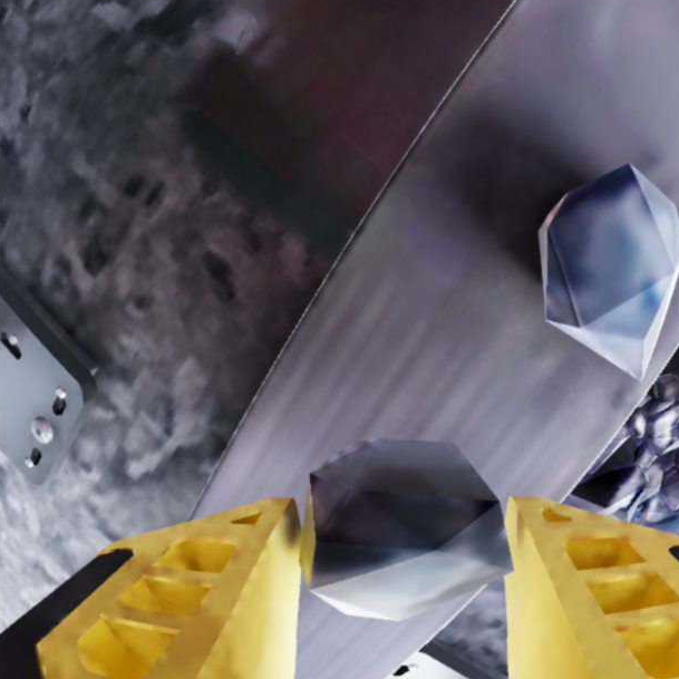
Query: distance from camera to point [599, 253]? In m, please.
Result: 0.07
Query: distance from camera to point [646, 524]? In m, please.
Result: 0.17
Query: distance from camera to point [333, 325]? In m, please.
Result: 0.11
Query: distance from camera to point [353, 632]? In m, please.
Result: 0.13
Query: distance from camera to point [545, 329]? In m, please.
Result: 0.10
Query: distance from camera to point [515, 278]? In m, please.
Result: 0.10
